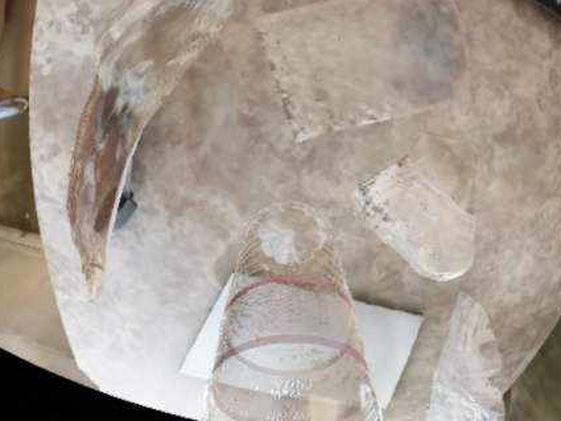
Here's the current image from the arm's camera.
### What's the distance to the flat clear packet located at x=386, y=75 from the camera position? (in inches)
I'd say 7.0 inches.

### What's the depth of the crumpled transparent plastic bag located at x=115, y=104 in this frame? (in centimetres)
I'd estimate 16.5 centimetres.

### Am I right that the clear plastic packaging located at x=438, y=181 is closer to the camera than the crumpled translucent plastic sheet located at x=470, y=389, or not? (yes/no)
Yes.

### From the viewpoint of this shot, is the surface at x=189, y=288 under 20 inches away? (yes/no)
Yes.

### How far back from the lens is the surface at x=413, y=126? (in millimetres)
The surface at x=413, y=126 sits about 200 millimetres away.

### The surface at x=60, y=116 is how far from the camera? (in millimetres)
Estimated at 203 millimetres.

